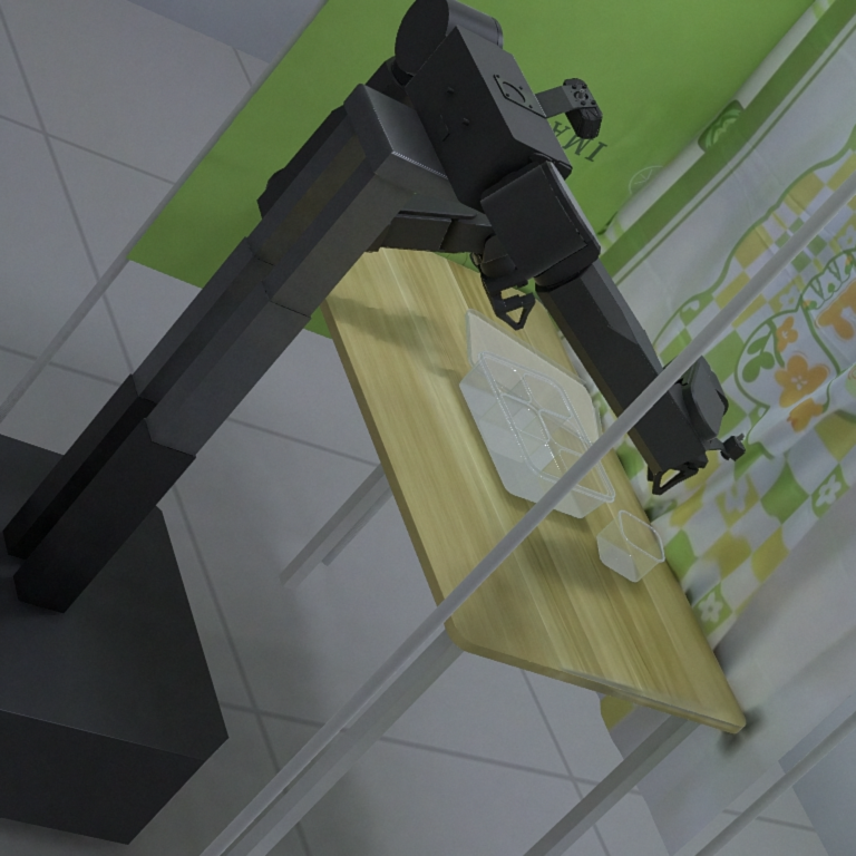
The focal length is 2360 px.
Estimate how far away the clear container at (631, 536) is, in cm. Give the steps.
True size ≈ 9.7 cm
Opposite edges: (607, 525), (652, 568)
Apparent size = √((652 − 607)² + (568 − 525)²) = 62 px
Depth = focal length × true size ÷ apparent size = 2360 × 9.7 ÷ 62 = 369.2 cm
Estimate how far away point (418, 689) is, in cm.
331.5
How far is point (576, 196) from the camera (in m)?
4.089
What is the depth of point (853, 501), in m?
3.539
